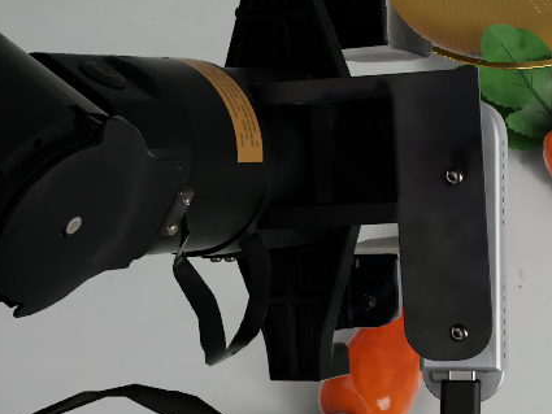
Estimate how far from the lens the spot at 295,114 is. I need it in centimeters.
55.8
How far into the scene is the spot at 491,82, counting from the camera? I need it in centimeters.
84.4
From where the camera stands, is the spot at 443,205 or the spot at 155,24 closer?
spot at 443,205
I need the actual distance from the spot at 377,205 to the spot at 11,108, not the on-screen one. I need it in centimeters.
12.6
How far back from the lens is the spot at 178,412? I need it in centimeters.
56.9
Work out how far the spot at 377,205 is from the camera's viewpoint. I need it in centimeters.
53.3
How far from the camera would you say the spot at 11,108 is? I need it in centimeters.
45.2
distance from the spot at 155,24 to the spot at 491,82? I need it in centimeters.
16.5
